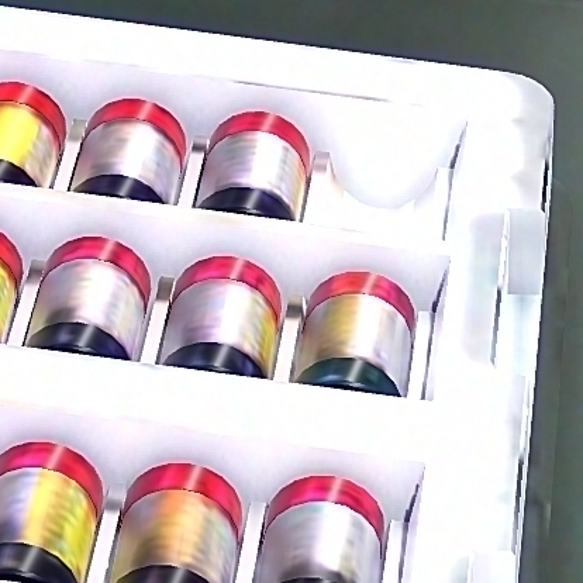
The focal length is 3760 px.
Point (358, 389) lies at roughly 61 cm from the camera.
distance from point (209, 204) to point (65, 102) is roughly 5 cm
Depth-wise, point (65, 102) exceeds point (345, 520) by 11 cm.
